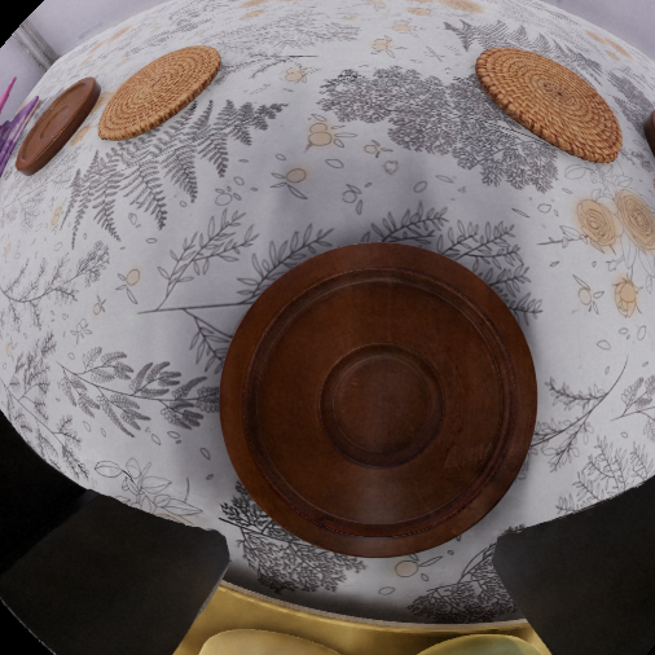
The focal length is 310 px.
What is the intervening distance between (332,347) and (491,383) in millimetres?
56

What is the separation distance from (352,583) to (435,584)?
3.4cm

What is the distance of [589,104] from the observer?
0.11m

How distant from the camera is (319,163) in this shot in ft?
0.41

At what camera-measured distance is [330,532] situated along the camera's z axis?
0.287 feet

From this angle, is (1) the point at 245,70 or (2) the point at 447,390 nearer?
(2) the point at 447,390

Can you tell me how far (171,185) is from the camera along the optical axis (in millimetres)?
133

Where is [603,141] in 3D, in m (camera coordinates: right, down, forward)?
(0.158, -0.110, 0.106)

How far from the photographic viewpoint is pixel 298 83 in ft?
0.45

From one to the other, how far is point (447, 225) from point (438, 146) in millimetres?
43

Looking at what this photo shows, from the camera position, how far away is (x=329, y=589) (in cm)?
9.5

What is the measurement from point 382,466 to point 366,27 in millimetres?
261

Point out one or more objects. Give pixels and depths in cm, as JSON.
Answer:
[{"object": "woven tan coaster", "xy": [167, 99], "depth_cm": 14.0}]

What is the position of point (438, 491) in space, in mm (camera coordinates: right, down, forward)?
(36, 55, 90)

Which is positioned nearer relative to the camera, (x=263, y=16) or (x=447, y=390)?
(x=447, y=390)

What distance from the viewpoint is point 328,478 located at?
0.10m

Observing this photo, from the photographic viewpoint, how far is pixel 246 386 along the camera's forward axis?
9.9 centimetres

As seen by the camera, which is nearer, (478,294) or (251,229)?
(478,294)
